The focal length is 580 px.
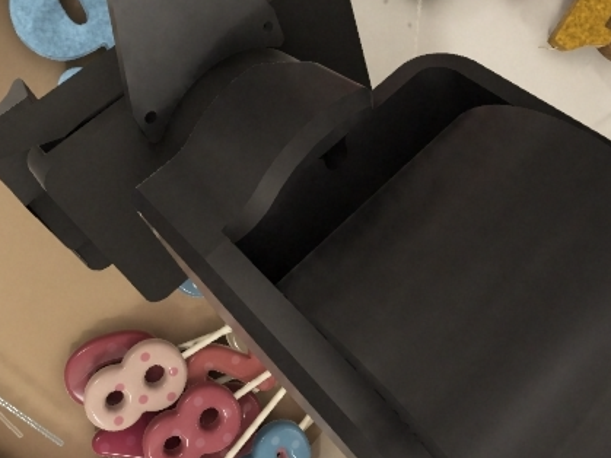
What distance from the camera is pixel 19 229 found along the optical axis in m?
0.262

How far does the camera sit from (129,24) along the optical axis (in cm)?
12.4

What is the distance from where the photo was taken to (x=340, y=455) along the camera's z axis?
0.328 metres

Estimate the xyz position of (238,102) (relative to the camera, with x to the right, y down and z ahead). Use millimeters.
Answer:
(-15, -28, 125)

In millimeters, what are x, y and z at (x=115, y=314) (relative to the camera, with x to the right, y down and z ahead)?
(-94, 41, 288)

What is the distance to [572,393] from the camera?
0.098 m

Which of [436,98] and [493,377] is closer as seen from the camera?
[493,377]

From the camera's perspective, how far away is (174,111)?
0.146m

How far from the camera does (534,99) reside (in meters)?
0.120

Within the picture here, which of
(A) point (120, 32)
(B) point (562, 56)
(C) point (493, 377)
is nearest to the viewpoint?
(C) point (493, 377)

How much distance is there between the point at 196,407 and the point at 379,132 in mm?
201

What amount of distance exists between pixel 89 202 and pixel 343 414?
86 mm

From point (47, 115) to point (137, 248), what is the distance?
45 millimetres

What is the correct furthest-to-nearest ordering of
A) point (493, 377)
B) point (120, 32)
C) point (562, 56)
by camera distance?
1. point (562, 56)
2. point (120, 32)
3. point (493, 377)

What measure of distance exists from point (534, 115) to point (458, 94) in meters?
0.024

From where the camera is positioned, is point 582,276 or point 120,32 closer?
point 582,276

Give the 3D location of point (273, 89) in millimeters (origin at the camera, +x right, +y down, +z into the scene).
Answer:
(-7, -31, 124)

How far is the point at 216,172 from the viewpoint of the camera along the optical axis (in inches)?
4.82

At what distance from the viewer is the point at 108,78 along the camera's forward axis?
152mm

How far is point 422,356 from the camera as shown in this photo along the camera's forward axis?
0.092 meters

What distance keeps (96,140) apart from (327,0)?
77 mm

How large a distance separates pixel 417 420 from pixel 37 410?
0.246 m
